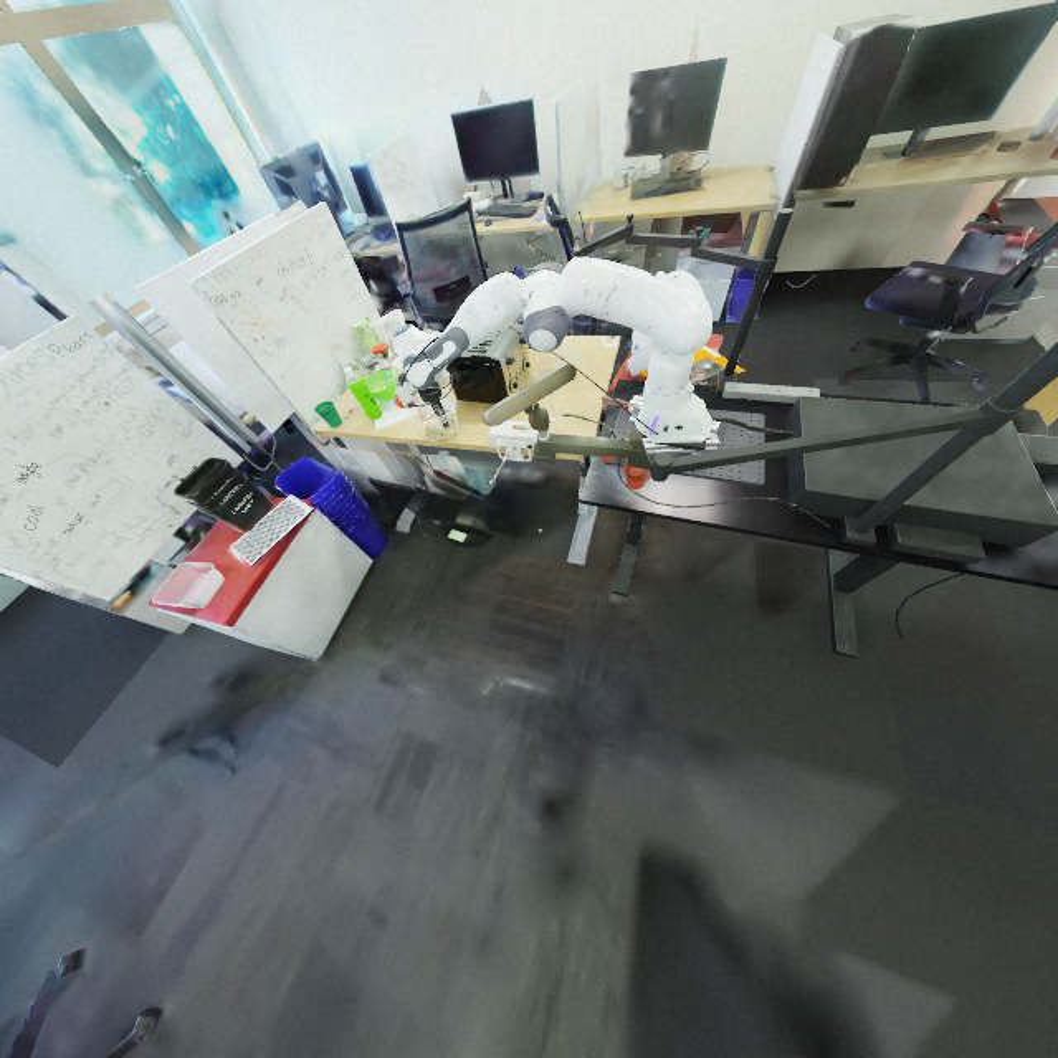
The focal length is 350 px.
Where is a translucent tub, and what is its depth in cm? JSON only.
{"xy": [200, 577], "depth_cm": 133.2}
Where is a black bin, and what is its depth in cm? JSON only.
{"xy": [235, 513], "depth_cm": 136.1}
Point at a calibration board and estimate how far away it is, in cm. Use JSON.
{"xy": [263, 531], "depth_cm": 141.1}
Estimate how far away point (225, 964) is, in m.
1.132
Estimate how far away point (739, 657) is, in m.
1.412
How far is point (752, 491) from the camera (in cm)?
98.8
